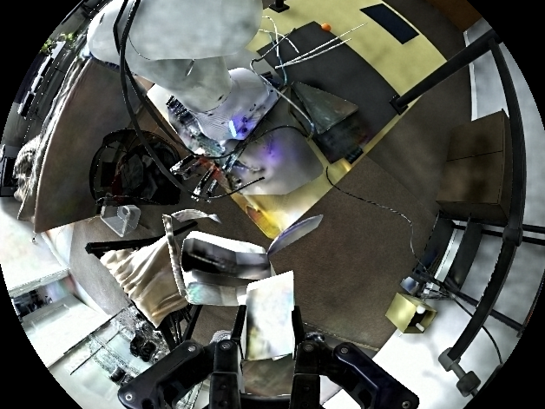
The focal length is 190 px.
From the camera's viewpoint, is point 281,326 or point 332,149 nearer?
point 281,326

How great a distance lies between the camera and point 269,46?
19.54 inches

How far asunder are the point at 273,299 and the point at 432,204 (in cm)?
178.2

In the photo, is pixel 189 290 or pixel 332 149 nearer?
pixel 189 290

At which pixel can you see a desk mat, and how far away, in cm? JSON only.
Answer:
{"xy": [360, 82], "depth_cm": 49.8}

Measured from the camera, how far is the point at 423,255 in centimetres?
122.8

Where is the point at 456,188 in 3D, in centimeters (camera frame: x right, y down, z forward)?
(141.3, -12.0, 100.8)

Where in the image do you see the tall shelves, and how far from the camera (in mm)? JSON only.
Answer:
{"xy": [458, 263], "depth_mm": 873}

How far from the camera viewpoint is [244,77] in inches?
14.42

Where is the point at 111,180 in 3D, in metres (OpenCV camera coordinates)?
(-0.978, -0.147, 0.883)

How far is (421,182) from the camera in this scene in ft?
4.115

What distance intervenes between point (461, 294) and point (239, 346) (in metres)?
1.442

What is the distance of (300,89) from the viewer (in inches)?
19.17

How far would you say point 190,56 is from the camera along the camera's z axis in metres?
0.147

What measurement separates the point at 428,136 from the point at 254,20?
1.827m

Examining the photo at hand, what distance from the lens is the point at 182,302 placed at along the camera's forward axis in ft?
1.635

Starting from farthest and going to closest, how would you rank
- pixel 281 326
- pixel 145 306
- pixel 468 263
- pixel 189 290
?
pixel 468 263 → pixel 145 306 → pixel 189 290 → pixel 281 326

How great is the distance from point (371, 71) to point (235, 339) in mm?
763

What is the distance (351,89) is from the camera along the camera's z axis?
1.640 ft
